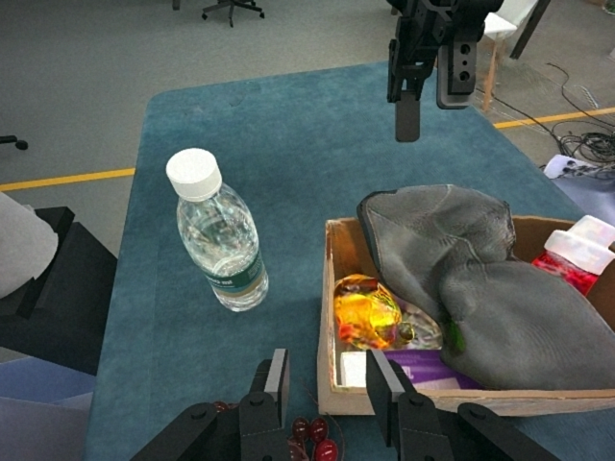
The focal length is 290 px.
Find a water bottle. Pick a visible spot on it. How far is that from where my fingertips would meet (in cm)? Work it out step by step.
Where the fingertips would meet: at (328, 372), depth ≈ 14.1 cm
Water bottle: at (214, 240), depth ≈ 22.4 cm
Ahead = object depth − fingertip depth = 22.4 − 14.1 = 8.3 cm
Right of the fingertips ≈ -8.2 cm
Down from the fingertips ≈ -6.2 cm
Total distance = √(ahead² + right² + down²) = √(8.3² + (-8.2)² + (-6.2)²) = 13.2 cm
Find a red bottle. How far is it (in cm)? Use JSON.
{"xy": [585, 279], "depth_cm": 21.8}
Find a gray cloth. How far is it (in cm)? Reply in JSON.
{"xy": [447, 267], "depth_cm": 24.8}
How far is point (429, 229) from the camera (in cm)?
23.1
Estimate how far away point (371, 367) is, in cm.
13.5
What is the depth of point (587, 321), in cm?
20.4
